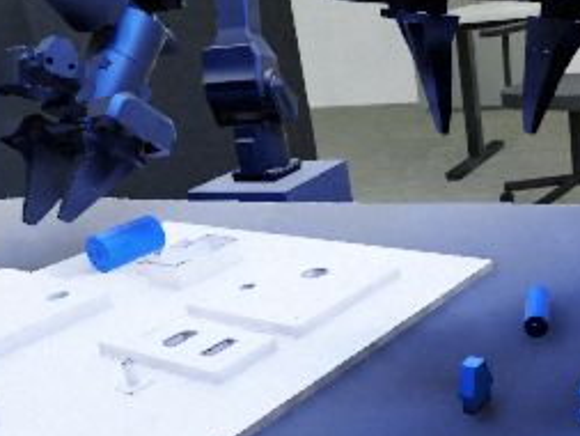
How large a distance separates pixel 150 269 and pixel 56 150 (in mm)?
179

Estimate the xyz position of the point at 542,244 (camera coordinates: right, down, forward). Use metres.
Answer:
(0.198, 0.020, 0.625)

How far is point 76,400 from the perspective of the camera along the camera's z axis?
50.3 cm

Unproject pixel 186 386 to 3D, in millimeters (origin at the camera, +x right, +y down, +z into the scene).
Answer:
(-58, 98, 491)

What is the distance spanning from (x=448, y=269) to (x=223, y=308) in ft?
0.532

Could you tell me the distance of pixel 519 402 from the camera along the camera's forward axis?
1.341 ft

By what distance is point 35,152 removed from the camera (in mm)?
767

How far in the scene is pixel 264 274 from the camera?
0.629 meters

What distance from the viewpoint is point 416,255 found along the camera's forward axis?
0.634 metres

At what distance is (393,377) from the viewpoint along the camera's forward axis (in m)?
0.464

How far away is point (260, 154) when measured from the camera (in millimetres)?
990

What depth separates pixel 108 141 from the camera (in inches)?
27.65
